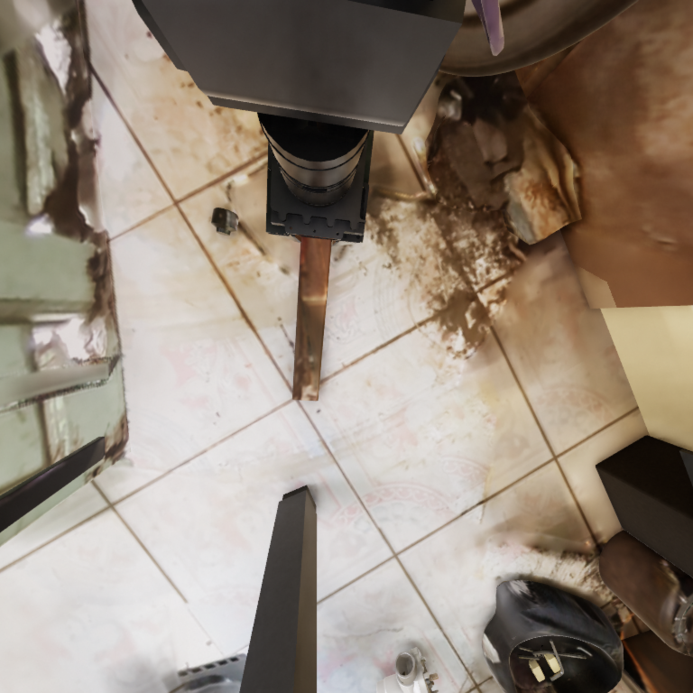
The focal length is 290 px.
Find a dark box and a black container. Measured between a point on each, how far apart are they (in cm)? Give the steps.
Dark box: at (652, 468), depth ≈ 42.2 cm
Black container: at (540, 624), depth ≈ 43.3 cm
Gap in the image plane ≈ 28.7 cm
Depth gap = 43.3 − 42.2 = 1.1 cm
Straight-line distance = √(gap in the image plane² + depth gap²) = √(28.7² + 1.1²) = 28.7 cm
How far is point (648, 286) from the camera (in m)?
0.354
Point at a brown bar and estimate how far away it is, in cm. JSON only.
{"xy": [305, 372], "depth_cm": 38.3}
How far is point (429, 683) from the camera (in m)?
0.447
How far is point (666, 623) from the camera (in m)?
0.398
